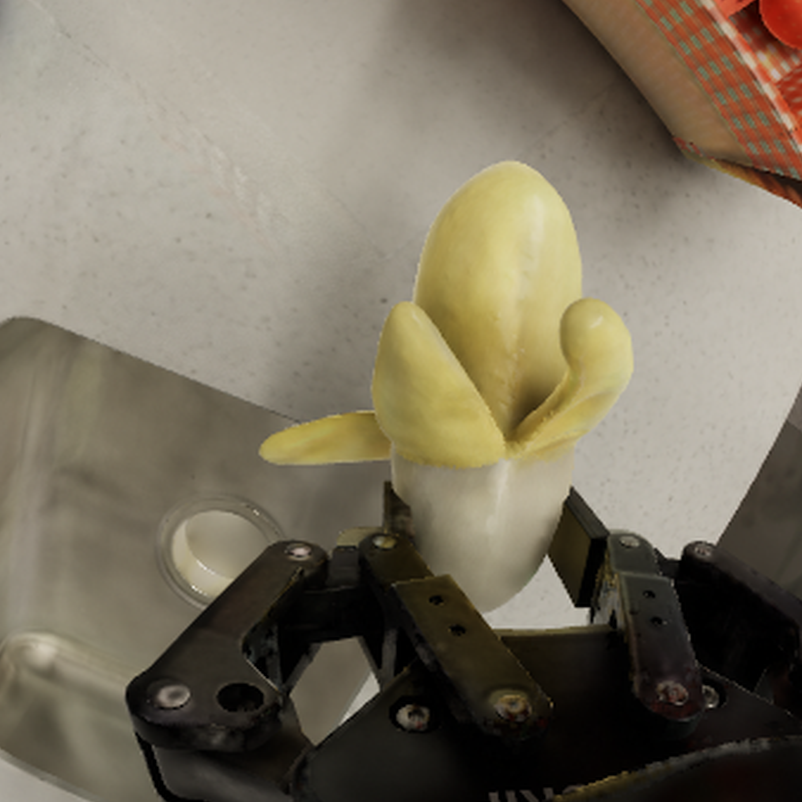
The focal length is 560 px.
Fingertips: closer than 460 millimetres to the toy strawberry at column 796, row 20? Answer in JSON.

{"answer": true}

